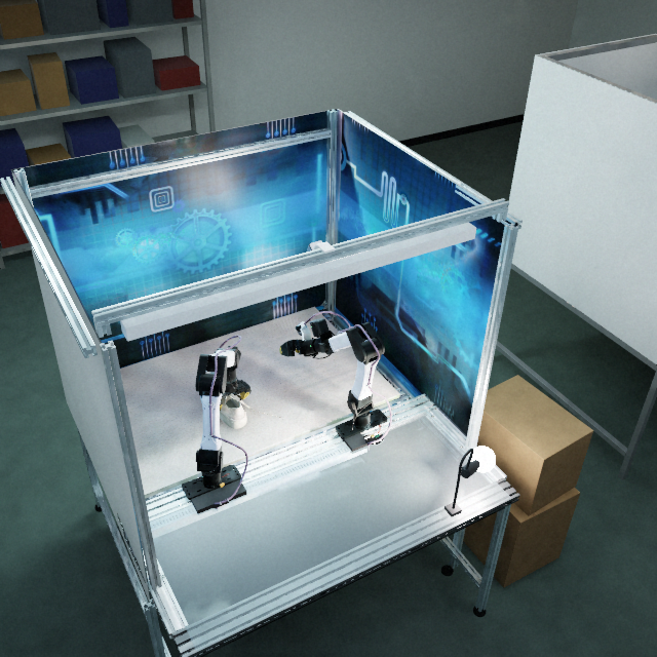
Range to the point at (656, 175)?
A) 3.0 metres
B) 6.0 metres
C) 1.5 metres
A
What depth does the camera see the point at (156, 210) at?
A) 5.6 metres
B) 0.7 metres
C) 1.4 metres
D) 2.8 metres
D
What's the distance between the point at (156, 210) and the point at (356, 187)?
A) 0.5 metres
B) 0.4 metres
C) 0.8 metres
C
Measure the point at (656, 175) to the point at (252, 654), straight line.
A) 1.6 metres
B) 1.0 metres
C) 2.5 metres
C
What's the depth to the point at (577, 430)?
A) 2.9 metres
B) 4.1 metres
A
